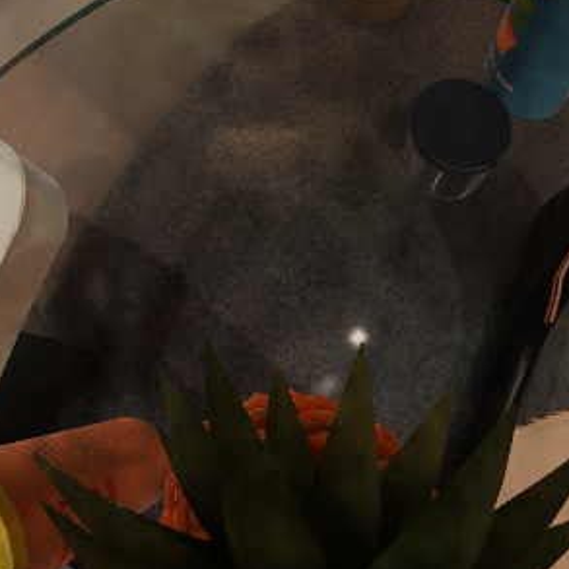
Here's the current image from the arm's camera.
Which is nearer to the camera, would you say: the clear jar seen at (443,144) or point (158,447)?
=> The clear jar seen at (443,144)
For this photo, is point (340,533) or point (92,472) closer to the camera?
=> Point (340,533)
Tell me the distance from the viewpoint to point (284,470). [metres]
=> Roughly 0.099 metres
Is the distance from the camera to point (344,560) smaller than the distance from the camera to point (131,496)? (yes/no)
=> Yes
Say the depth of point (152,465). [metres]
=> Roughly 0.320 metres
